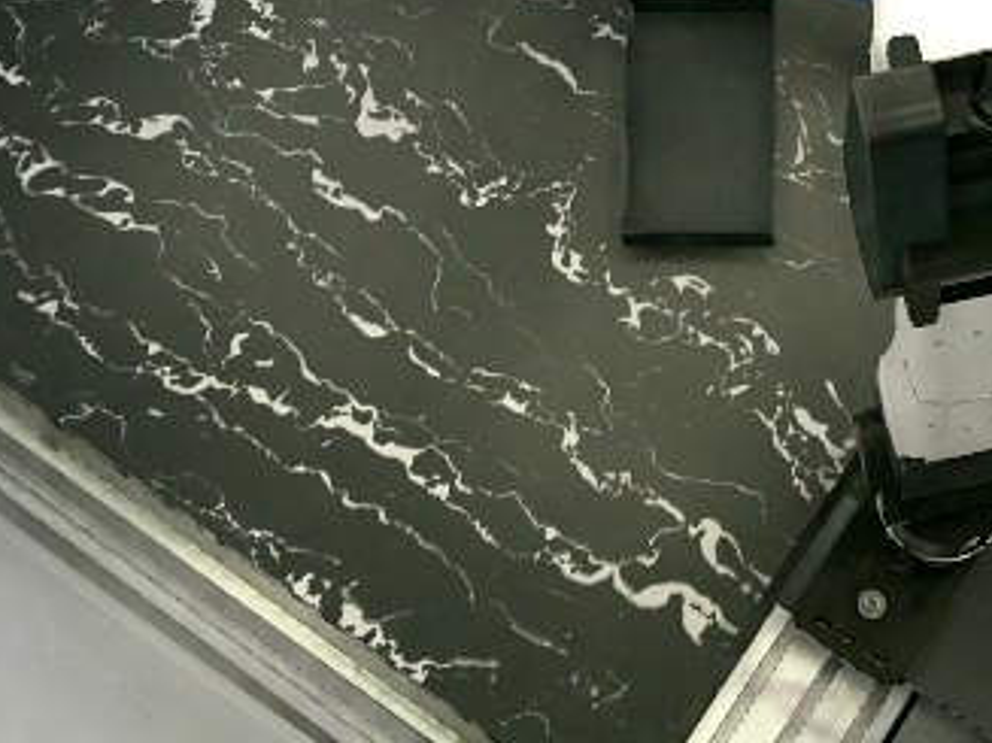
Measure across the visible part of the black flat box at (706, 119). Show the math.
True span ≈ 9.2 cm
Edges: (625, 117), (776, 121)
Span in the image = √((776 - 625)² + (121 - 117)²) = 151 px
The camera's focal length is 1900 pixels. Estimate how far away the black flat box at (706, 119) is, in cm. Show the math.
Depth = focal length · true span / span in the image = 1900 · 9.2 / 151 = 115.8 cm
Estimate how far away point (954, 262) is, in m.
0.72
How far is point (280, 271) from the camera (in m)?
1.14
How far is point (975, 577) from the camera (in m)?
1.06
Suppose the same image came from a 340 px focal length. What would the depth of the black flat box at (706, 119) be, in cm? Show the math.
Depth = focal length · true span / span in the image = 340 · 9.2 / 151 = 20.7 cm
